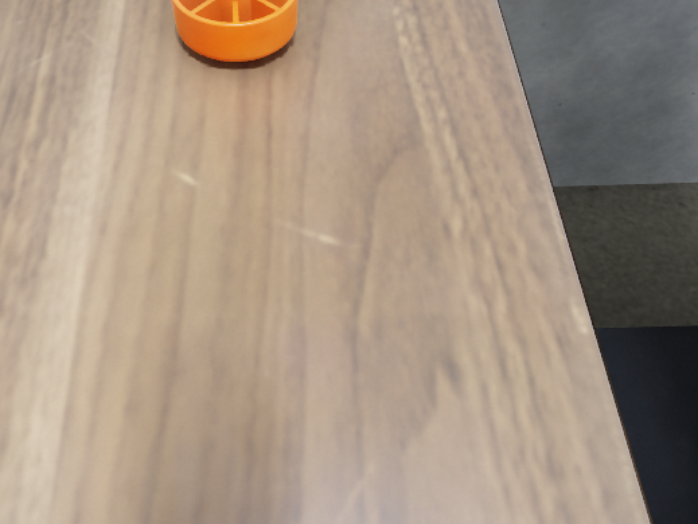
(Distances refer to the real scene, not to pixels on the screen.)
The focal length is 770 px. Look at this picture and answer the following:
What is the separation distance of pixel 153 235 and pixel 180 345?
0.029 metres

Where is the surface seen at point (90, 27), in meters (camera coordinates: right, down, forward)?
(-0.072, -0.066, 0.213)

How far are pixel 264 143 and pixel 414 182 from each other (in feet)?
0.127

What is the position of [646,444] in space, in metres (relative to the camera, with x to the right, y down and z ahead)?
(0.306, 0.188, 0.812)

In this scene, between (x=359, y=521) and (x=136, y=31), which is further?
(x=136, y=31)

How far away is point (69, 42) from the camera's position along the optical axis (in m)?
0.209

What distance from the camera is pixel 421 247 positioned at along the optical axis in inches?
6.93

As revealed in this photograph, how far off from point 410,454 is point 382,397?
0.013 meters

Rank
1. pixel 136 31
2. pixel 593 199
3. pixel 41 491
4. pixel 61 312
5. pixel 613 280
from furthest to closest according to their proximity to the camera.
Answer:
pixel 593 199 → pixel 613 280 → pixel 136 31 → pixel 61 312 → pixel 41 491

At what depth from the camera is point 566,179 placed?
1.333 meters

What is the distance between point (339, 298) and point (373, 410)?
0.026 m

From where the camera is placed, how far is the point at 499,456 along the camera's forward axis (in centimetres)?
14.9

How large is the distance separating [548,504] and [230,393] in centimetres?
6.3

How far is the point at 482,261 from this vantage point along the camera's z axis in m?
0.175

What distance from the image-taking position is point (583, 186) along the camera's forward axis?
135.1 centimetres

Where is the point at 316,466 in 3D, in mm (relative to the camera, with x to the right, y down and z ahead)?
(-6, 38, 145)

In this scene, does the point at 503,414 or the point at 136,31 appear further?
the point at 136,31

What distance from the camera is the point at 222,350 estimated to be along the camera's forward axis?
0.158 metres

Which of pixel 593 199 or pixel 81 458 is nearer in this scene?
pixel 81 458

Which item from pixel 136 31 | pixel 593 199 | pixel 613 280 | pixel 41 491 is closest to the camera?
pixel 41 491

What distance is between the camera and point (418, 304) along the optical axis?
0.549ft

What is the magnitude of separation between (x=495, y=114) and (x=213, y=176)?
75 millimetres

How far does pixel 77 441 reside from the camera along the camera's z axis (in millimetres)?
145
